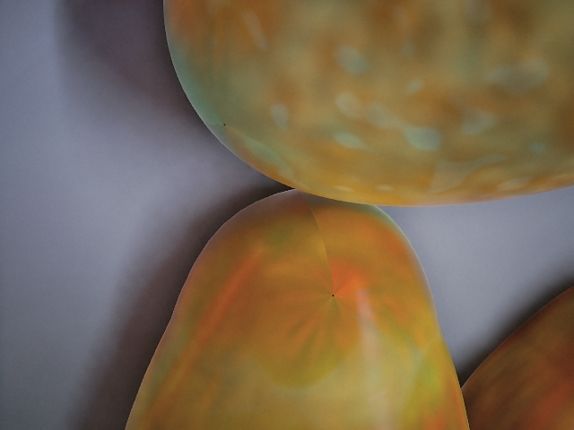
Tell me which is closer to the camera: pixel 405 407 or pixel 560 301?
pixel 405 407

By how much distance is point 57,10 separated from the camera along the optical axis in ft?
0.22

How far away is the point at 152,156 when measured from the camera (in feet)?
0.25

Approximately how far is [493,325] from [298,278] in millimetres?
56

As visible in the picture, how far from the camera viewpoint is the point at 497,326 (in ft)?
0.34

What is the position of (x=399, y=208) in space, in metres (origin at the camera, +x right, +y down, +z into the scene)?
(0.018, -0.001, 0.089)

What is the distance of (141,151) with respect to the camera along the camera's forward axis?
0.248 feet

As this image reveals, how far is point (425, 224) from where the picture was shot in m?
0.09

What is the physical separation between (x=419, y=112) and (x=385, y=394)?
38 millimetres

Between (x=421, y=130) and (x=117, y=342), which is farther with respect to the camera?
(x=117, y=342)

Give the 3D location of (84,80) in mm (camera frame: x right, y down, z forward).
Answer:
(-26, -17, 70)

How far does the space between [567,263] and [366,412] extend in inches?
2.27

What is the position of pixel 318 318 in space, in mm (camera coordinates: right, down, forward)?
(4, 12, 64)

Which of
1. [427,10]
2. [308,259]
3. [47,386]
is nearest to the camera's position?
[427,10]

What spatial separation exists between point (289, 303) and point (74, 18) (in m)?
0.04

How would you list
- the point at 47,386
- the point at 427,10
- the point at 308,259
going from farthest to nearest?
the point at 47,386
the point at 308,259
the point at 427,10

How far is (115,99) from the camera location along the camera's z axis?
2.84 inches

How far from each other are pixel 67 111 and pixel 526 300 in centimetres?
8.6

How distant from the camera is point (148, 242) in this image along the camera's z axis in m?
0.08

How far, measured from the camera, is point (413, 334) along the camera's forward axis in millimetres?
70

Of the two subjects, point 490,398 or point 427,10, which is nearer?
point 427,10

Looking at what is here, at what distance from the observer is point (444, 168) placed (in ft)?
0.17
